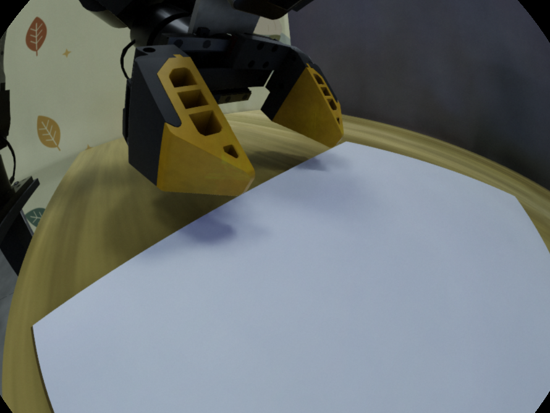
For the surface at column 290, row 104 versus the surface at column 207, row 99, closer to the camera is the surface at column 207, row 99.
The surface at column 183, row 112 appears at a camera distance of 7.1 cm.
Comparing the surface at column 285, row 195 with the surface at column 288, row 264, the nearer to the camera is the surface at column 288, row 264.
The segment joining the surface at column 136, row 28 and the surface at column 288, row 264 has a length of 22.2 cm.
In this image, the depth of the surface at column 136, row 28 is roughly 12.7 cm.
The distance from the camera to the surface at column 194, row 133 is 7.3 cm.
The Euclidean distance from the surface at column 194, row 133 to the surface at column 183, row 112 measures 1.0 cm.
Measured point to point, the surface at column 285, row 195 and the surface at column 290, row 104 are 8.6 cm apart.
